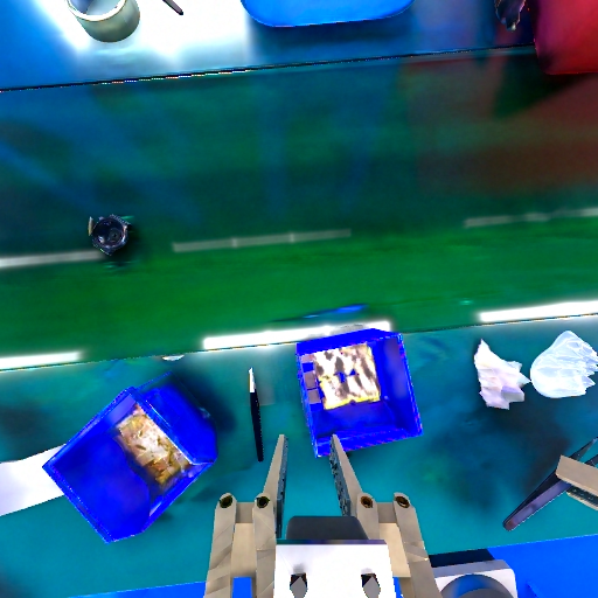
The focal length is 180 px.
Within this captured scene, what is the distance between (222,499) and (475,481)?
13.28 inches

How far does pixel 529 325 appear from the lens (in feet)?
0.808

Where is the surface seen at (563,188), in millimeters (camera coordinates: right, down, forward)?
(385, -160, 258)

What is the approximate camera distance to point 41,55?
0.257m

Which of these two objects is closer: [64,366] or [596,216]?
[64,366]

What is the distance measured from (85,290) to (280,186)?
30.3 centimetres

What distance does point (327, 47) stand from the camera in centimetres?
26.3

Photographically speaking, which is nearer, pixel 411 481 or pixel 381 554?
pixel 381 554

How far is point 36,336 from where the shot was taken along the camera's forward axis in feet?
0.777

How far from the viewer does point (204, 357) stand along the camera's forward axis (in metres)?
0.238

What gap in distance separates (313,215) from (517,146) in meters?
0.319

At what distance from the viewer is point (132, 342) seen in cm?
23.8

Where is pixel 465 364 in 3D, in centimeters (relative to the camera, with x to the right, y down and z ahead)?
(22.7, 9.0, 24.2)

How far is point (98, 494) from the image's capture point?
183 millimetres

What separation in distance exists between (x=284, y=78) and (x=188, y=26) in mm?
162

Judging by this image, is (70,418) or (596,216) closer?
(70,418)

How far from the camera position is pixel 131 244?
24.5 cm
